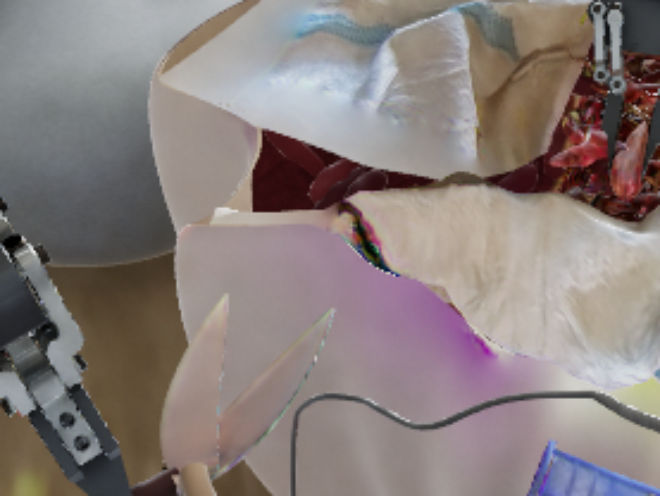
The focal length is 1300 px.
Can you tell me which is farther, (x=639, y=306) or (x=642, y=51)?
(x=642, y=51)

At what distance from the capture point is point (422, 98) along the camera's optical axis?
36.25 inches

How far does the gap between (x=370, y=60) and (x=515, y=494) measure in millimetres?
328

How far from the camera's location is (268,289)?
0.842 meters

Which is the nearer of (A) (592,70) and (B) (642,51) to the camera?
(B) (642,51)

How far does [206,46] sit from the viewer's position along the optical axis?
939mm

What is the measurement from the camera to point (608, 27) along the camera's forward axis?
35.40 inches

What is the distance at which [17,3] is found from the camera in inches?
48.14

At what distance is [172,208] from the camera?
1033 mm

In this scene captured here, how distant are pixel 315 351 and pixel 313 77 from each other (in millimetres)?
431

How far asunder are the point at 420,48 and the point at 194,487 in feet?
1.719

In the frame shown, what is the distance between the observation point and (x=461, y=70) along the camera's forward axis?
3.019 feet

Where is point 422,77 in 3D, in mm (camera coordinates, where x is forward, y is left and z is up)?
(921, -66, 121)

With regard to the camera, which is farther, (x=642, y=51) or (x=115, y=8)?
(x=115, y=8)

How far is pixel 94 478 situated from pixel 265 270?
1.255 feet

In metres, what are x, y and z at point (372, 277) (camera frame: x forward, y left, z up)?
(0.805, -0.027, -0.018)

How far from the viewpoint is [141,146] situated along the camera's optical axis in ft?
3.880
